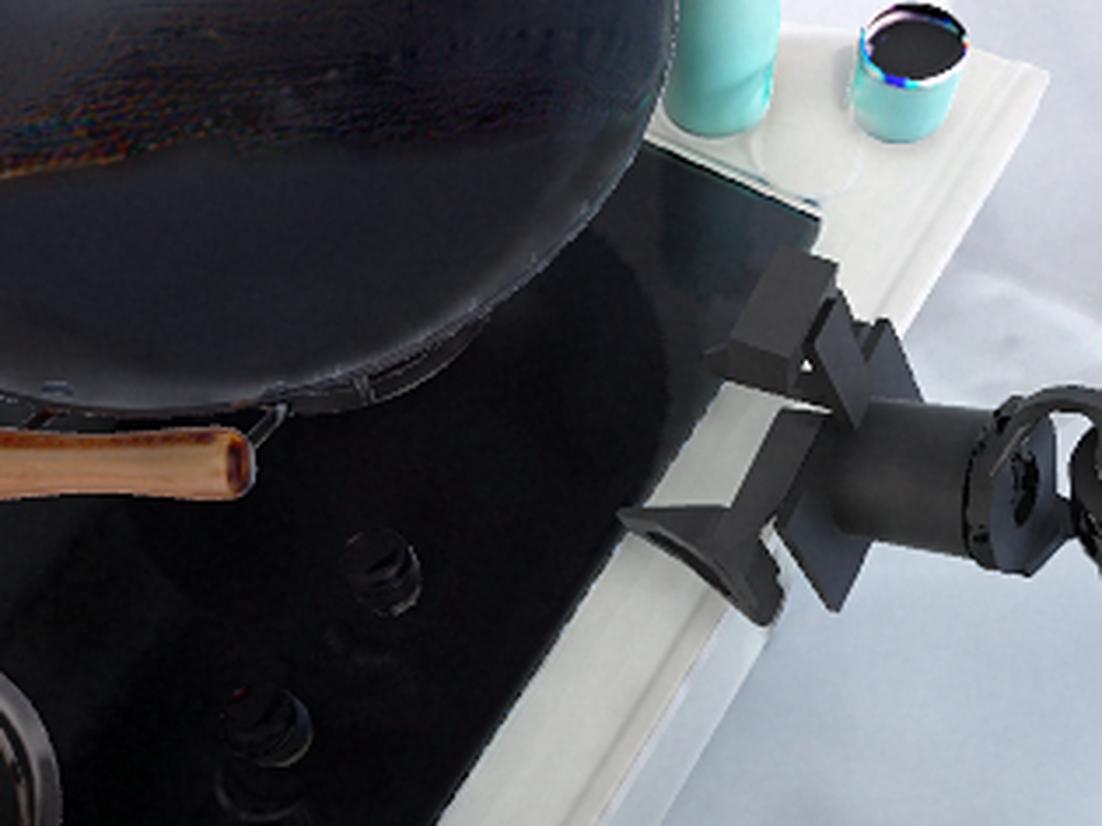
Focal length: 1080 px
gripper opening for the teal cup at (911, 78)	6 cm
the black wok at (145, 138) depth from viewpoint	60 cm
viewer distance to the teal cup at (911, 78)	63 cm
